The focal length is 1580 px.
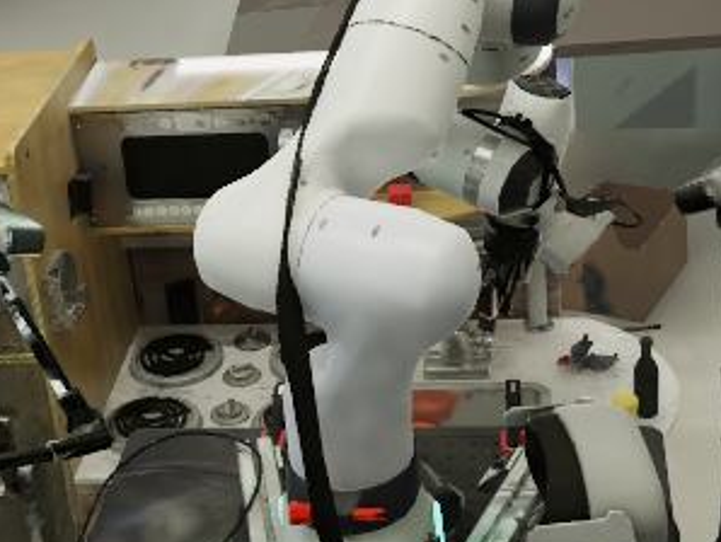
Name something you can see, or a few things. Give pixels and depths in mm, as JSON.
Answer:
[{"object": "black bottle", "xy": [647, 366], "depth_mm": 2014}]

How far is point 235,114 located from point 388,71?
736 millimetres

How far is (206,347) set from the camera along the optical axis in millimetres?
2263

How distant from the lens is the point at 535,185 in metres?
1.79

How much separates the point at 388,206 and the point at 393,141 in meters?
0.06

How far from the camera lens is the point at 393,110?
128.8 cm

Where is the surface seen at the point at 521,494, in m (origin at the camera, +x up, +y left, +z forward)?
(-0.221, -0.159, 1.580)

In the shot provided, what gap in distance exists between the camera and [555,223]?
1918 millimetres

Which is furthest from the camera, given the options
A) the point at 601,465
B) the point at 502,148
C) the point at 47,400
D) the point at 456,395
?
the point at 456,395

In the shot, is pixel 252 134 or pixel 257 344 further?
pixel 257 344

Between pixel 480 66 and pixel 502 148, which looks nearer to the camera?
pixel 480 66

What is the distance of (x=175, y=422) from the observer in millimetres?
2090

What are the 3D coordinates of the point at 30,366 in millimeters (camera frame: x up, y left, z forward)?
(-118, 408, 1949)

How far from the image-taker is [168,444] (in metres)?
1.80

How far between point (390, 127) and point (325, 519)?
12.61 inches

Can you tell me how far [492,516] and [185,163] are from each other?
0.72 m

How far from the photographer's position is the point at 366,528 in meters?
1.36

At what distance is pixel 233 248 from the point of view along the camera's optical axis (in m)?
1.29
